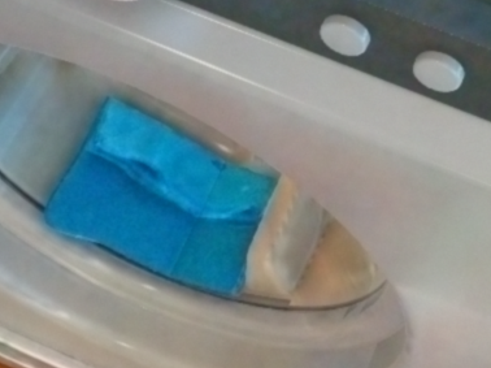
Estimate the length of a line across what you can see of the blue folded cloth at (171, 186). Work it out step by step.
Real span ≈ 7.3 cm
Opposite edges: (135, 261), (193, 143)
Span in pixels = √((193 - 135)² + (261 - 143)²) = 131 px
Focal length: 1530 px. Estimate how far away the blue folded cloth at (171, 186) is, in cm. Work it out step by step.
Distance = focal length · real span / span in pixels = 1530 · 7.3 / 131 = 85.3 cm
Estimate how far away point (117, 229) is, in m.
0.792
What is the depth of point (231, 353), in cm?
78.4
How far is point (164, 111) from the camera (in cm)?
82.6
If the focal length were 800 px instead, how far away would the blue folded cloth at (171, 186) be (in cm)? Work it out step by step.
Distance = focal length · real span / span in pixels = 800 · 7.3 / 131 = 44.6 cm
